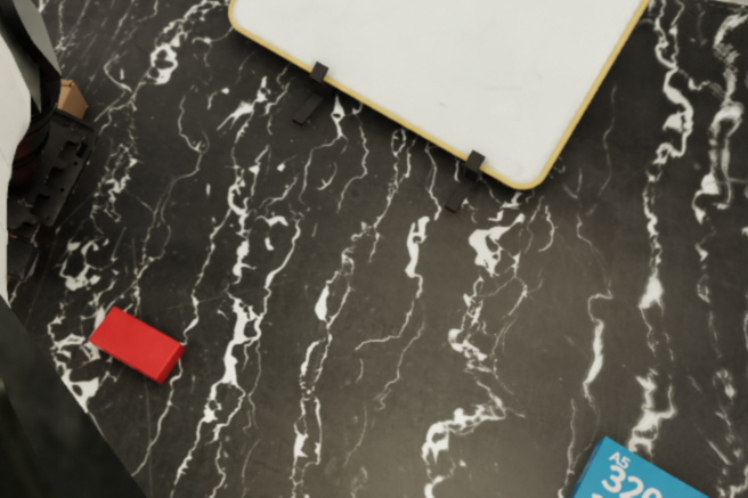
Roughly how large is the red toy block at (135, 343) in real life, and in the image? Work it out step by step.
Physical span ~ 6.0 cm
Opposite edges: (101, 323), (174, 366)
Apparent span = sqrt((174 - 101)**2 + (366 - 323)**2) = 85 px
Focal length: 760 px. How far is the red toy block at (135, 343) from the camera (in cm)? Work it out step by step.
Distance from the camera = focal length * physical span / apparent span = 760 * 6.0 / 85 = 53.6 cm
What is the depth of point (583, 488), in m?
0.477
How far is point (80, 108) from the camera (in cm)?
61.9
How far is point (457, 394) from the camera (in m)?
0.525
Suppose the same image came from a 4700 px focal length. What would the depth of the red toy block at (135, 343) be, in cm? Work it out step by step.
Distance from the camera = focal length * physical span / apparent span = 4700 * 6.0 / 85 = 331.8 cm
